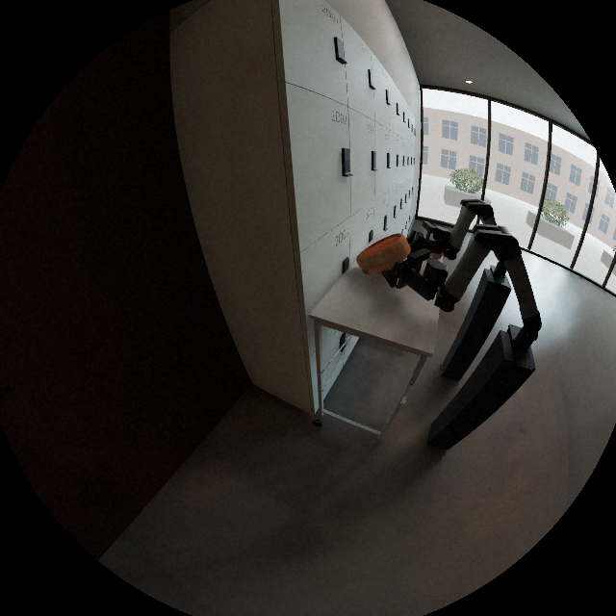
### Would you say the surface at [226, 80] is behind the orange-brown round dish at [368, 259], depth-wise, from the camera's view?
no

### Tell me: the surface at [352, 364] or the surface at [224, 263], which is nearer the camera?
the surface at [224, 263]

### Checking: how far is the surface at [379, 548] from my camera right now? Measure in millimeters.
about 570 millimeters

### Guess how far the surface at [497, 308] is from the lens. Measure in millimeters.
about 860 millimeters

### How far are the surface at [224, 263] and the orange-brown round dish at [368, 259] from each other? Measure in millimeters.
about 519 millimeters

